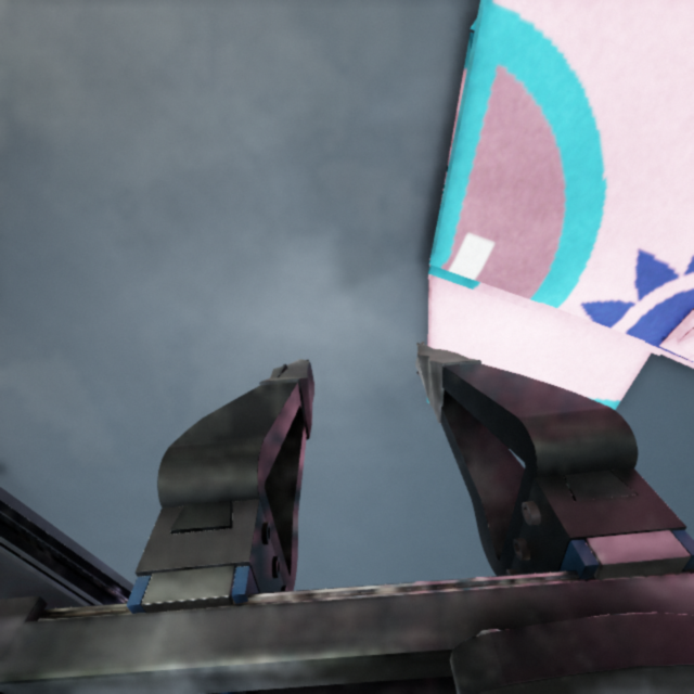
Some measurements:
* **closer to viewer the spot at (387, 549) vs the spot at (612, 200):** the spot at (612, 200)
* **the spot at (573, 196)–the spot at (421, 689) distance:** 163mm
* **d(the spot at (583, 91), the spot at (612, 200)):** 41mm
* **estimated depth of the spot at (399, 99):** 147mm
* **depth excess of the spot at (665, 209) over the spot at (421, 689):** 79mm
